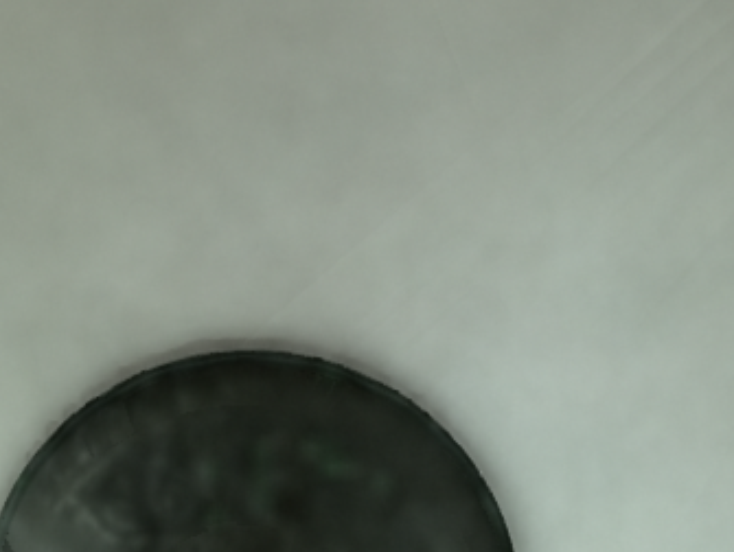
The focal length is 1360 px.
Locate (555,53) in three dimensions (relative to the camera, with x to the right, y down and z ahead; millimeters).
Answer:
(31, -37, 230)

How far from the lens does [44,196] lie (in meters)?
0.227

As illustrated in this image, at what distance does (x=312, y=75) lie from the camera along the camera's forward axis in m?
0.228

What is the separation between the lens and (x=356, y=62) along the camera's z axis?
228 millimetres

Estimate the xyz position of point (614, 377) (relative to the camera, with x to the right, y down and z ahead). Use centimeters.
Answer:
(4.3, 1.8, 23.8)

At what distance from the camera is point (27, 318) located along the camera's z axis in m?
0.229

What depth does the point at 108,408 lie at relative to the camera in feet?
0.750

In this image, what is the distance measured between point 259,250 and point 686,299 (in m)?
0.074

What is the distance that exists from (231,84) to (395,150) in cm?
3.0

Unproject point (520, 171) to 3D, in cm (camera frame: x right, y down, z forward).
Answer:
(2.6, -1.8, 23.2)

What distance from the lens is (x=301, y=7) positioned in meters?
0.226

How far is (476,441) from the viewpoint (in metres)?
0.238

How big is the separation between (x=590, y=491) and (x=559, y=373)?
22 millimetres

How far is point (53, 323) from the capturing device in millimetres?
230

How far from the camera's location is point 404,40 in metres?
0.228
